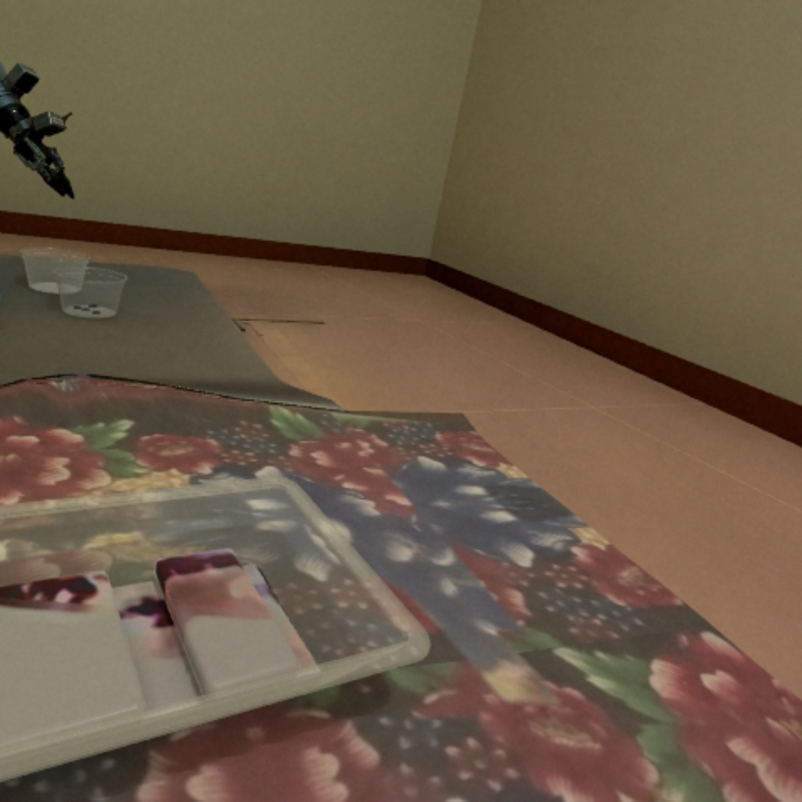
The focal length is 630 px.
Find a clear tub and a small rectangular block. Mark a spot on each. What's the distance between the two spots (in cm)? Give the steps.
Clear tub: at (81, 288), depth ≈ 100.3 cm
Small rectangular block: at (243, 627), depth ≈ 38.1 cm
Offset across the image ≈ 45.8 cm
Depth offset = 100.3 − 38.1 = 62.2 cm
Straight-line distance = √(offset across the image² + depth offset²) = √(45.8² + 62.2²) = 77.2 cm
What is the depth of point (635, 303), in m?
1.988
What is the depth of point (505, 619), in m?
0.461
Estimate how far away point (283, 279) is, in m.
2.567
